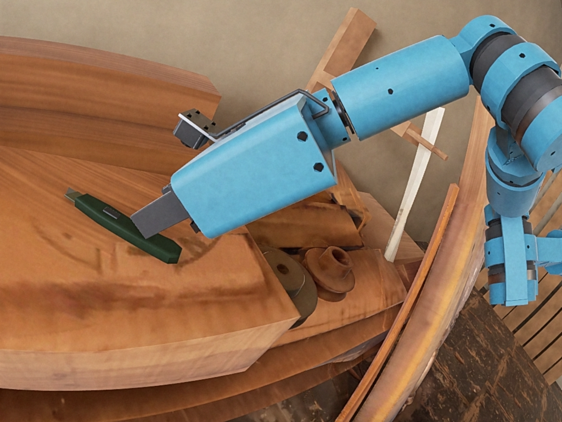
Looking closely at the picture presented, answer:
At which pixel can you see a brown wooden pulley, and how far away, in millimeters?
(337, 266), 538 millimeters

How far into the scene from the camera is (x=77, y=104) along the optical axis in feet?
1.581

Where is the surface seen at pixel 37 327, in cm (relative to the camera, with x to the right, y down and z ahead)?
(-17.5, 8.4, 14.5)

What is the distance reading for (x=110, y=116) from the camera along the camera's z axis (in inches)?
21.26

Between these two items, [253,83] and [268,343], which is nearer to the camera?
[268,343]

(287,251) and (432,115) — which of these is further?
(432,115)

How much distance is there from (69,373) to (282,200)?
0.795 ft

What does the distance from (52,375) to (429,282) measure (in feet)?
2.527

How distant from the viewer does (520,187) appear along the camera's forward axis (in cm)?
20.1

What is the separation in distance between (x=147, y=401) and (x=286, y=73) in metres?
1.108

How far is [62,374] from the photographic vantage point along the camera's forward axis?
179mm

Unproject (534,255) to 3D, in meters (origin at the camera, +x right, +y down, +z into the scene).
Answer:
(0.344, 0.060, 0.285)

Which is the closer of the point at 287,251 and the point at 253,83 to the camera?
the point at 287,251

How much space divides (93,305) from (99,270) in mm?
37

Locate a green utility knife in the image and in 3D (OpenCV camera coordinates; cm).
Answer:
(157, 243), at (-11.9, 3.1, 26.1)

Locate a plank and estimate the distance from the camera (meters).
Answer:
[90, 94], 0.486 meters

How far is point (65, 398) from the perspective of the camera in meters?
0.231

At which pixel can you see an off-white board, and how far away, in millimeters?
(420, 162), 744 millimeters

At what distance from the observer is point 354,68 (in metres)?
1.144

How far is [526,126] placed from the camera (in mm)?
117

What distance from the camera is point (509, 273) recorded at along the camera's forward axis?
0.932ft
